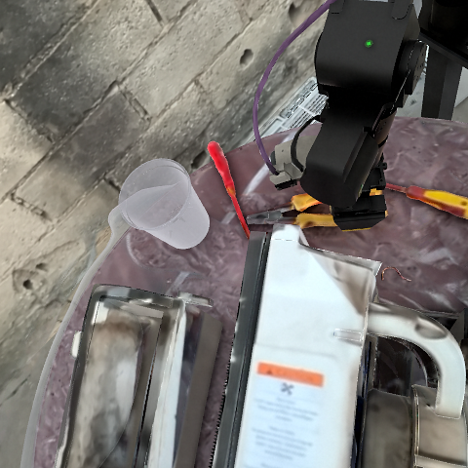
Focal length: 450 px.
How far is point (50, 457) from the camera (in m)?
0.701
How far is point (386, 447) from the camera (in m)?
0.372
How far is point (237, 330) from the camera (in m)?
0.372
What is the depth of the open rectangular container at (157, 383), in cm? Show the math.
Physical span ≈ 19.2 cm
Opposite edges: (72, 372), (207, 391)
Apparent span = √((207 - 72)² + (391 - 372)²) = 136 px
Distance = focal length · physical span / apparent span = 450 · 19.2 / 136 = 63.5 cm
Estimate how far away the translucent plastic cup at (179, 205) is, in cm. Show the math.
Physical span ≈ 15.2 cm
Opposite edges: (125, 180), (209, 220)
Apparent span = √((209 - 125)² + (220 - 180)²) = 93 px
Distance = focal length · physical span / apparent span = 450 · 15.2 / 93 = 73.5 cm
